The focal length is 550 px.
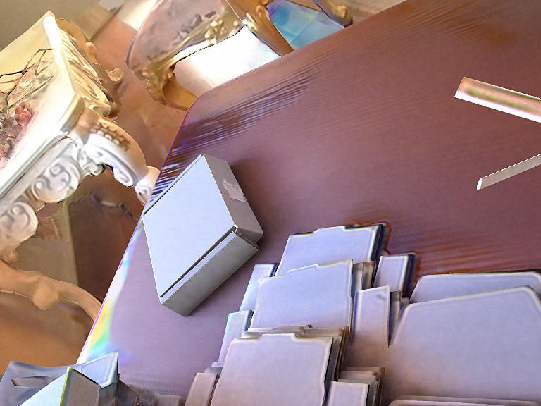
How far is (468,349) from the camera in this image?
0.255 m

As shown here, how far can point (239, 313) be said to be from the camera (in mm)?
373

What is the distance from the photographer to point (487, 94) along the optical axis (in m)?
0.161

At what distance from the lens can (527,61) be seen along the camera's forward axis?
34.6 centimetres

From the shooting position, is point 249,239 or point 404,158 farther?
point 249,239

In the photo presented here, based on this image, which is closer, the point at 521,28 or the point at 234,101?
the point at 521,28

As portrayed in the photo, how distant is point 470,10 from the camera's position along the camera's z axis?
411mm

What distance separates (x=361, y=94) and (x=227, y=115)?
178 mm

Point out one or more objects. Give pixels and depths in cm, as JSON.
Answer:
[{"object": "paper strip", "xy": [529, 103], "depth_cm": 15.8}, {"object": "cardboard box", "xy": [206, 245], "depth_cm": 41.2}, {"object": "box blank", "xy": [366, 273], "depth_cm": 32.7}, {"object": "flowers", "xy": [10, 142], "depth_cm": 157.3}]

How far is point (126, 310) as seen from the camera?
1.603ft

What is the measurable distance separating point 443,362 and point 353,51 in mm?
306

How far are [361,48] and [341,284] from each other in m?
0.239

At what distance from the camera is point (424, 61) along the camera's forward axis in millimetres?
412

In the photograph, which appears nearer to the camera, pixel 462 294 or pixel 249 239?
pixel 462 294

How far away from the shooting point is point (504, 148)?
1.050 ft

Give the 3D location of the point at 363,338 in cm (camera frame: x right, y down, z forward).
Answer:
(5.0, 7.3, 29.6)

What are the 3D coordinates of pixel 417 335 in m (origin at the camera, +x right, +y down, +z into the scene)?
(0.074, 0.066, 0.277)

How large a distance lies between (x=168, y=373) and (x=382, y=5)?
179.1 centimetres
